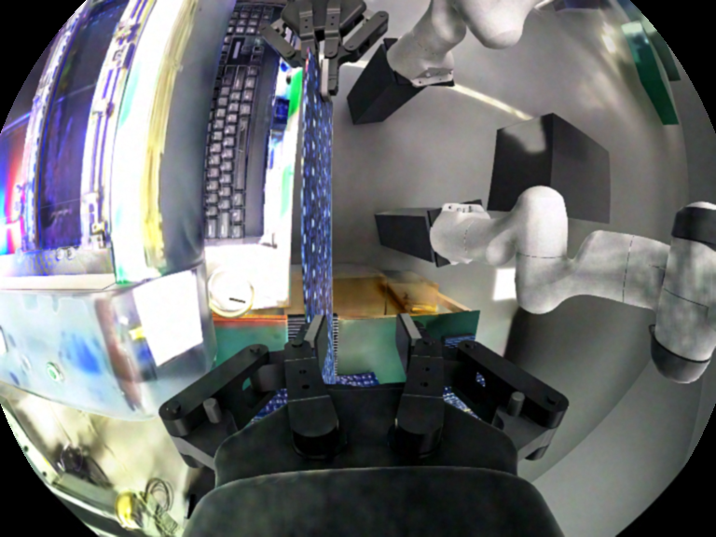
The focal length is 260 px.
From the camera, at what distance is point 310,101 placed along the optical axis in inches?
6.40

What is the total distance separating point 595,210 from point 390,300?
52.54 inches

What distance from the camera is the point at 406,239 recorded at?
88.8cm

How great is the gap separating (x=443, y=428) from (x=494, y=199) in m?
1.441

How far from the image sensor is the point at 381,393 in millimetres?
80

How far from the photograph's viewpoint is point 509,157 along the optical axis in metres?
1.144

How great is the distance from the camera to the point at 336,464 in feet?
0.167

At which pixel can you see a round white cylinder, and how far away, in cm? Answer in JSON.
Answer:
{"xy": [226, 314], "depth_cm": 37.1}

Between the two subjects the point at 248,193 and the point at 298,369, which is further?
the point at 248,193

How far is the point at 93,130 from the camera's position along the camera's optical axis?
16.7cm

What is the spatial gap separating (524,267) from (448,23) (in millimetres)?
553

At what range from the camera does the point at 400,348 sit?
142 mm

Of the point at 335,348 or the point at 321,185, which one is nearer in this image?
the point at 321,185

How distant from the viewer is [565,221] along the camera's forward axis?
37.1cm

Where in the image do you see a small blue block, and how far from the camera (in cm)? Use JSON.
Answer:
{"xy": [281, 103], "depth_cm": 32.3}

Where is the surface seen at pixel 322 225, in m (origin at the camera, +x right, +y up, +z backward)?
(-0.033, 0.039, -0.236)

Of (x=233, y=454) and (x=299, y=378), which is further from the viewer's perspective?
(x=299, y=378)

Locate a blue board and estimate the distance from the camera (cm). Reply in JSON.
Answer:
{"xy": [322, 277], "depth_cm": 24.3}

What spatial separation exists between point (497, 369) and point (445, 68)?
80.0 cm

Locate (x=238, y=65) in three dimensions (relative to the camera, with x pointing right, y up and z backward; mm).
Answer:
(-193, 326, -305)

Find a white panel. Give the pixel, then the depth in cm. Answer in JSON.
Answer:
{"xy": [179, 313], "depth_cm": 24.6}
